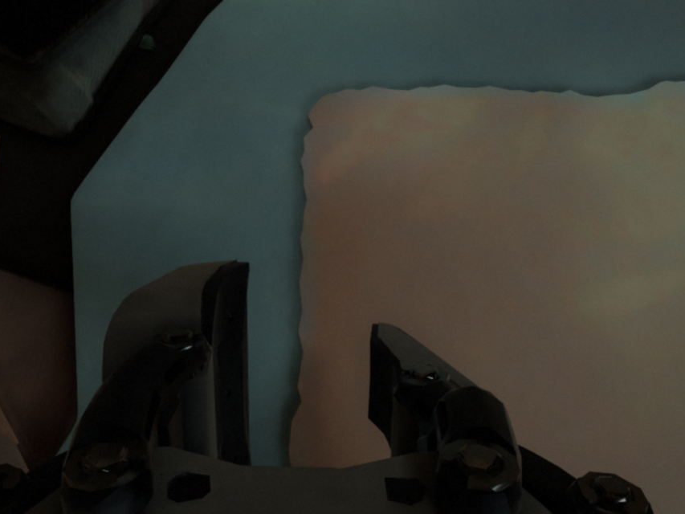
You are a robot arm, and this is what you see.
Q: how far between the spot at (219, 30) and the spot at (566, 206)
Measure in cm. Answer in JSON.
A: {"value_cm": 17.0}
Q: What's the spatial distance between the spot at (150, 324) and the spot at (485, 79)? Measure in cm. Answer in JSON.
A: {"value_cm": 19.1}
Q: Give the 3D distance separating the spot at (595, 67) and the spot at (344, 47). Measure in cm. Answer in JSON.
A: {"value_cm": 11.2}
